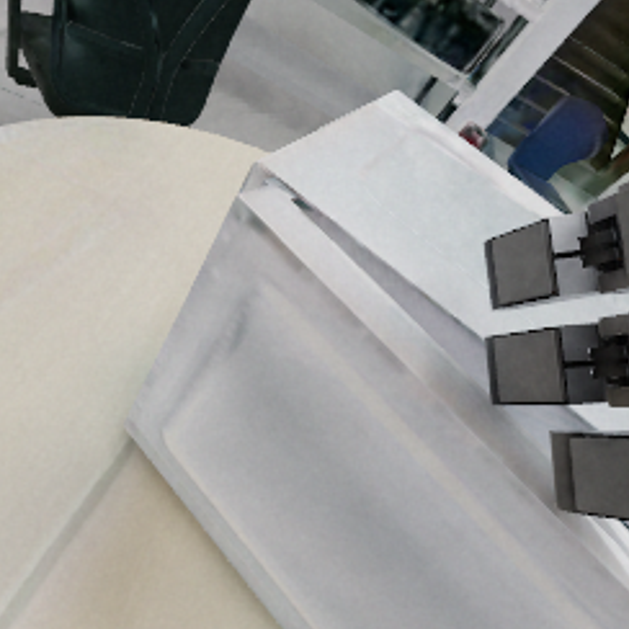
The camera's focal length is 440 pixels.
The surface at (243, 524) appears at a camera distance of 298mm.
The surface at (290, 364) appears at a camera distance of 226mm.
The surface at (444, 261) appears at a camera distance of 272mm.
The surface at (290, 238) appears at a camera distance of 208mm.
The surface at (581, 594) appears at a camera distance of 190mm.
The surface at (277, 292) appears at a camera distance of 215mm.
